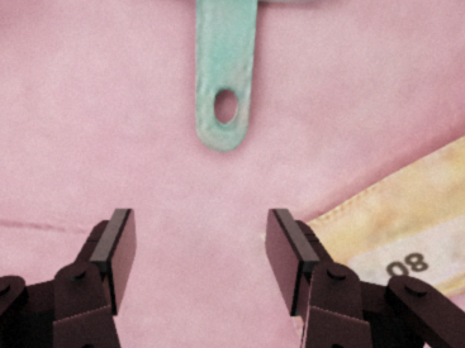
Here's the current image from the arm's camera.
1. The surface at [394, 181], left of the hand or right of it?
Right.
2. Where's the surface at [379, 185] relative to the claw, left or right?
Right.
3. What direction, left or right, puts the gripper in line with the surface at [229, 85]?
Right.
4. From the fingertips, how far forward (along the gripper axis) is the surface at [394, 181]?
53 millimetres.
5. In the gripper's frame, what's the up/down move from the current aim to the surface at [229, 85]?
Up by 53 millimetres.
